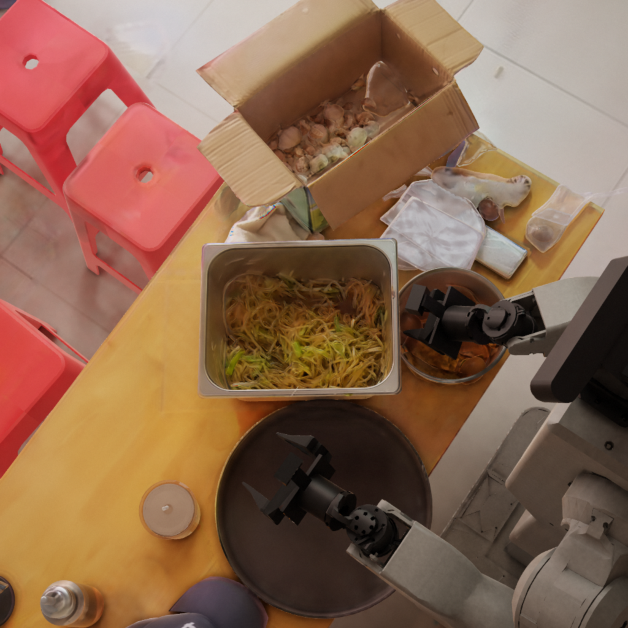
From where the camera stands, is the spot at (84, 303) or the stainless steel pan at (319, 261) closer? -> stainless steel pan at (319, 261)
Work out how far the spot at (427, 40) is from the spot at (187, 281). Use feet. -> 1.9
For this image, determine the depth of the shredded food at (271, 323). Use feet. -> 6.1
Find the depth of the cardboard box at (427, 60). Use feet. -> 5.9
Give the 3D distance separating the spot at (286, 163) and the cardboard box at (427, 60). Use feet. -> 1.0
